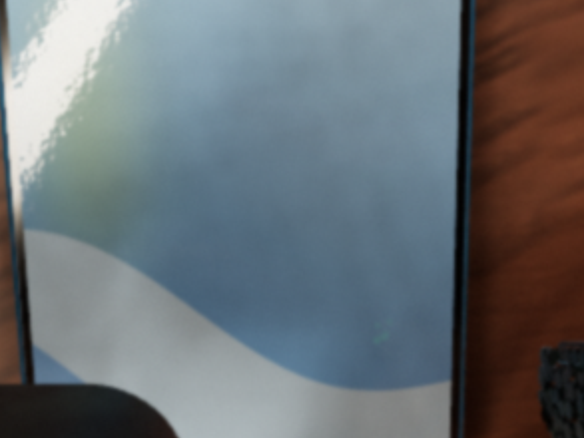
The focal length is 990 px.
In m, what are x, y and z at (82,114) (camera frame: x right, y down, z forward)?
(-0.033, -0.017, 0.157)

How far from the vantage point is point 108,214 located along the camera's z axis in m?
0.161

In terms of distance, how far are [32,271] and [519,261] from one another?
8.3cm

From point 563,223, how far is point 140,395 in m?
0.078

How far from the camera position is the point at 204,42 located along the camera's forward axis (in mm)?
155

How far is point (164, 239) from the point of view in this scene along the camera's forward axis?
0.532ft

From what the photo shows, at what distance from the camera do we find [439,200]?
162 millimetres

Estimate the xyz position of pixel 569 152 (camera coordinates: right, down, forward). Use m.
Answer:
(0.047, -0.011, 0.170)

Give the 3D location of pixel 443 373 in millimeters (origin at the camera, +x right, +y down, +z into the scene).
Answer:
(26, 26, 169)

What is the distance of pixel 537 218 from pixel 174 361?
6.7 centimetres

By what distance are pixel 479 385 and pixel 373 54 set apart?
0.064 metres

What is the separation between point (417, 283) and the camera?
0.165m

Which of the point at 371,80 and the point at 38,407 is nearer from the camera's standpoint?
the point at 38,407

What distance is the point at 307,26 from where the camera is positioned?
0.508 feet

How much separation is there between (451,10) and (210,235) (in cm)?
5.2

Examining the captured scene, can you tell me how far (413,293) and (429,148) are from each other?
2.5 centimetres

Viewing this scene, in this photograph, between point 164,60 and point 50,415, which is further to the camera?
point 164,60

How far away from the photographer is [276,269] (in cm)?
16.4

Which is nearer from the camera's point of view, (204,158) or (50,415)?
(50,415)

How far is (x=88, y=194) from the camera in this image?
16.0 centimetres

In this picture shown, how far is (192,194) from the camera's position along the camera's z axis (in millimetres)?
161
